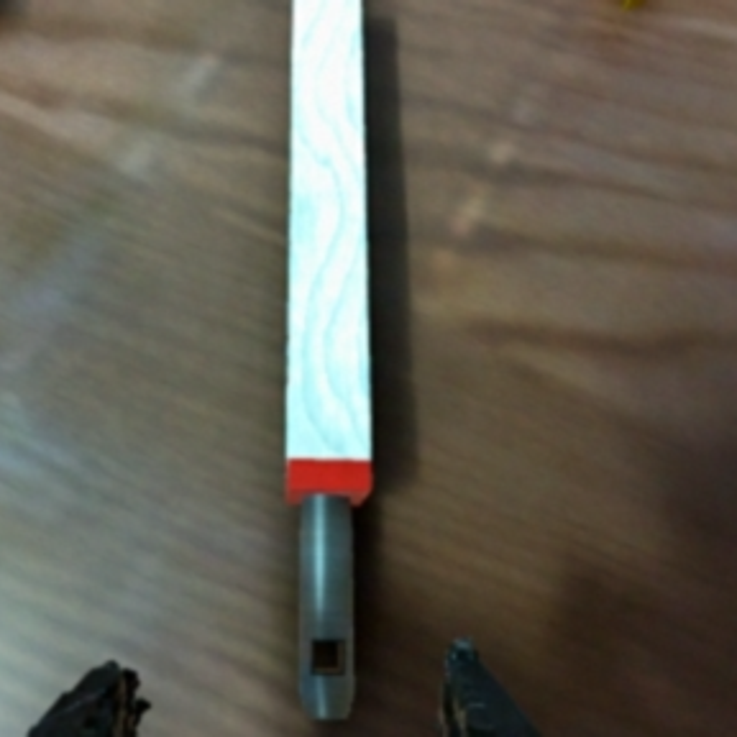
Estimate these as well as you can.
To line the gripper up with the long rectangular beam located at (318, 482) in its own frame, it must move 0.002 m up.
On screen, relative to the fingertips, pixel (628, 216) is higher.
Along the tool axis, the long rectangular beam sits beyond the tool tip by 0.045 m.
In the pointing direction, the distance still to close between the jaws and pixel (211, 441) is 0.068 m.
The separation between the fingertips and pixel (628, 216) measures 0.142 m.
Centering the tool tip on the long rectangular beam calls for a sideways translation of 0.006 m to the right.
